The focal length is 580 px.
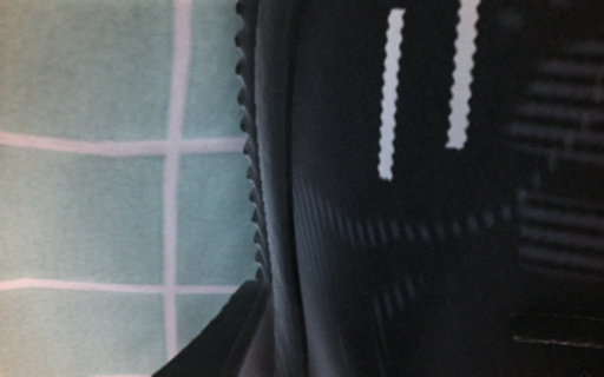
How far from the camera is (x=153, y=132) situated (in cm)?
12.6

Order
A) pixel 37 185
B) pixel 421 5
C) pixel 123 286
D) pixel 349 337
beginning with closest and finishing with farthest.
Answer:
pixel 421 5, pixel 349 337, pixel 37 185, pixel 123 286

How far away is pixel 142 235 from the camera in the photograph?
14.1cm

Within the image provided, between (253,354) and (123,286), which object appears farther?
(123,286)

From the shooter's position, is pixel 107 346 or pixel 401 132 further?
pixel 107 346

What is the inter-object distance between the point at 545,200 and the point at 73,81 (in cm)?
8.8

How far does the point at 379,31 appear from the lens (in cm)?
8.6

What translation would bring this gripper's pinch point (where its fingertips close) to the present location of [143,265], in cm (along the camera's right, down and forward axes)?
(-8.5, -0.7, 3.1)

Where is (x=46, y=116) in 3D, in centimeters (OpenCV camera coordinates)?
(-5.1, -1.4, 11.6)

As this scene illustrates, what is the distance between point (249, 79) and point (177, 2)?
0.02 meters

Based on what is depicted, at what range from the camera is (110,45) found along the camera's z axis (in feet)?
0.37

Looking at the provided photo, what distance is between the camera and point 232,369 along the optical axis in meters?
0.08

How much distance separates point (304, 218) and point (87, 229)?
0.179 feet

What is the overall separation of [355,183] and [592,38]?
1.55 inches

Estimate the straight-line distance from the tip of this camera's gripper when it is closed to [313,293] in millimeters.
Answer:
43

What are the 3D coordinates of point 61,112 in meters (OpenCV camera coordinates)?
(-0.048, -0.015, 0.117)

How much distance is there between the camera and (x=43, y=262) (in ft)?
0.45

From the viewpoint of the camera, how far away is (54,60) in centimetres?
11.1

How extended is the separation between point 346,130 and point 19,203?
75mm

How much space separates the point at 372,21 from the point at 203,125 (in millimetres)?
54

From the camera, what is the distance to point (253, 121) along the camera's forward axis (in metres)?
0.12

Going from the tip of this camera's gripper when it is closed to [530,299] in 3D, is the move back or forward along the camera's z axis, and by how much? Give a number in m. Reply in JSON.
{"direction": "back", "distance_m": 0.031}

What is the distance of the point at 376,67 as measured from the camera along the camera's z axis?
0.09m

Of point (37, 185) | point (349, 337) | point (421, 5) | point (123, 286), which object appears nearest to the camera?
point (421, 5)

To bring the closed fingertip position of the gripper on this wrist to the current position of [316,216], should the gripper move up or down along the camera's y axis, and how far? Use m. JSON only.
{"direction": "up", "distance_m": 0.022}

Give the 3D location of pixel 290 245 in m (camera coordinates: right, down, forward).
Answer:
(-0.002, 0.012, 0.121)

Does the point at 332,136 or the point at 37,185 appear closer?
the point at 332,136
